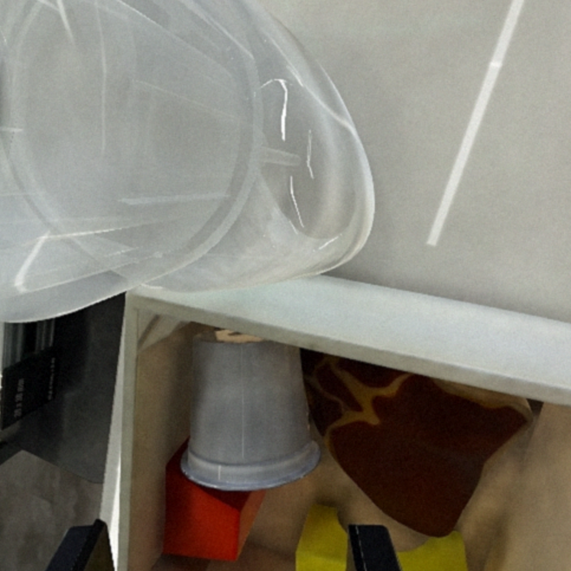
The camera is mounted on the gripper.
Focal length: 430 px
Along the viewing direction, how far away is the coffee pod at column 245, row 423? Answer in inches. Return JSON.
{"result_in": 5.3}
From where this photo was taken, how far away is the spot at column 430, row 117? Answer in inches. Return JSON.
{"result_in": 5.7}
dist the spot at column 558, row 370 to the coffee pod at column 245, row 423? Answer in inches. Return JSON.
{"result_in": 3.4}
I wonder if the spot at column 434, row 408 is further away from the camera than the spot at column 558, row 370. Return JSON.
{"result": true}
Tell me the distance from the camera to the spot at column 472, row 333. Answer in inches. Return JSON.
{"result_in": 4.7}
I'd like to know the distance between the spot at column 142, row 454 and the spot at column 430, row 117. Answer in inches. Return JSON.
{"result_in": 5.6}
